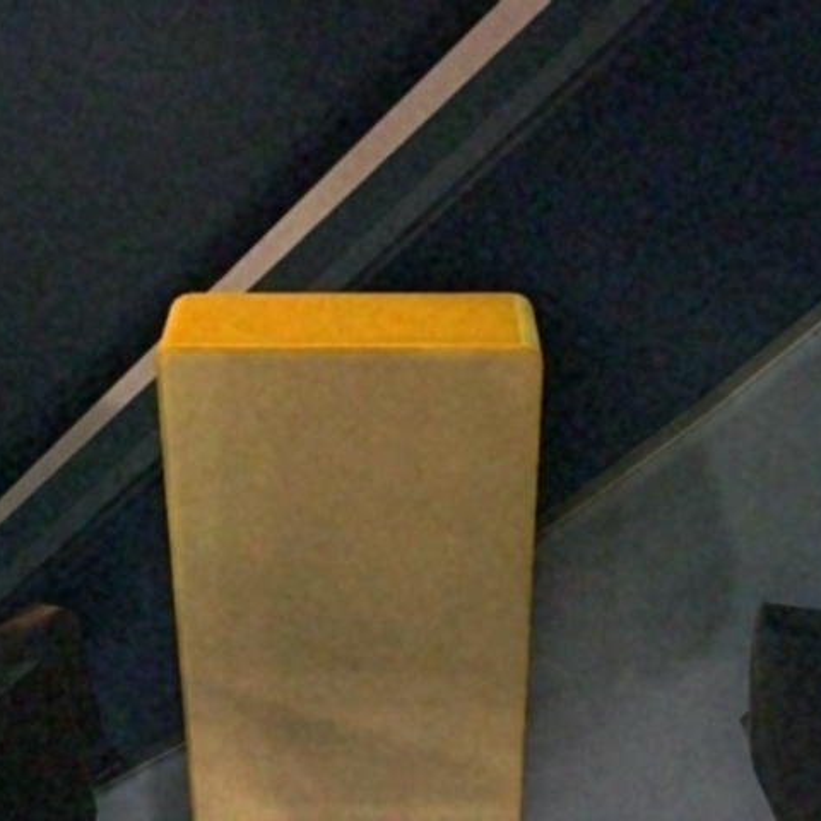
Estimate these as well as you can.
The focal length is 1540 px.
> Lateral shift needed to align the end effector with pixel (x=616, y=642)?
Right: 1.7 centimeters
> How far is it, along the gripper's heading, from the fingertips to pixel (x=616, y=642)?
0.7 centimeters
